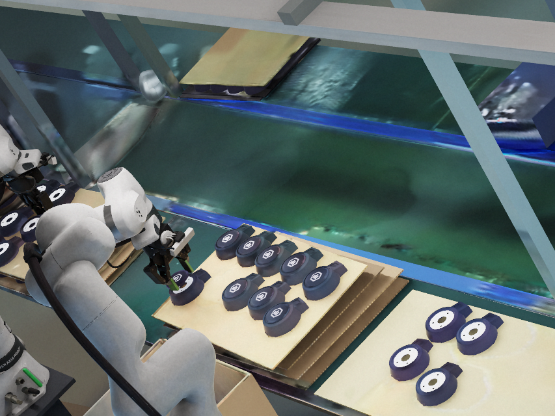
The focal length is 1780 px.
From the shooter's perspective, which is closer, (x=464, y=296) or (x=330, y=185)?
(x=464, y=296)

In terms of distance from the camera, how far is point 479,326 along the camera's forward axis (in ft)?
12.74

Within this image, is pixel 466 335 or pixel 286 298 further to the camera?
pixel 286 298

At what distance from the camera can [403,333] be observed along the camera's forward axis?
404.0cm

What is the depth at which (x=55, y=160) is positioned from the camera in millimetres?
5057

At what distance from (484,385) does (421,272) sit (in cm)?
49.1

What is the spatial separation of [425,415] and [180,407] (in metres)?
0.52

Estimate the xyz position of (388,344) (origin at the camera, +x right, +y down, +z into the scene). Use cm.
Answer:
(25.1, 31.1, 403.5)

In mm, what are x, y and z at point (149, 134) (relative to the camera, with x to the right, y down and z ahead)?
(-392, -224, 5435)

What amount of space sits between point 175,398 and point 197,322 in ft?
2.00

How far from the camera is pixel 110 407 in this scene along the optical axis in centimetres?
433.3

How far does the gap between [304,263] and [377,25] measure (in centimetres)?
117.8

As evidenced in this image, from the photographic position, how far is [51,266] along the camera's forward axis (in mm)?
3750

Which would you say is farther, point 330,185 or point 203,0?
point 330,185

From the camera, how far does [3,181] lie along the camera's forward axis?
4.97 m

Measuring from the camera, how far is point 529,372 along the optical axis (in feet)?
12.22

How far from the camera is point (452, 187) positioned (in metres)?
4.41
